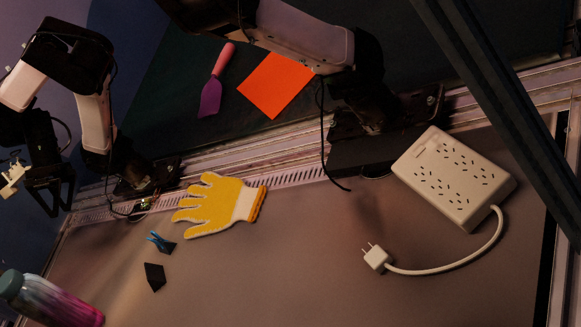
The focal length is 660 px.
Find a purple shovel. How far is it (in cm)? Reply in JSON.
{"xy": [213, 97], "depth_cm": 142.1}
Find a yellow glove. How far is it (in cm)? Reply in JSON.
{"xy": [238, 197], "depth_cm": 117.5}
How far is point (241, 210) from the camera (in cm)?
115.2
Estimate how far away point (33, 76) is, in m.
1.154
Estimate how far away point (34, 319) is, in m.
1.175
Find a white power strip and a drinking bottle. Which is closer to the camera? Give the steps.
White power strip: at (450, 188), depth ≈ 85.8 cm
Drinking bottle: at (62, 305), depth ≈ 118.7 cm
Comparison: 85.8 < 118.7
Answer: white power strip
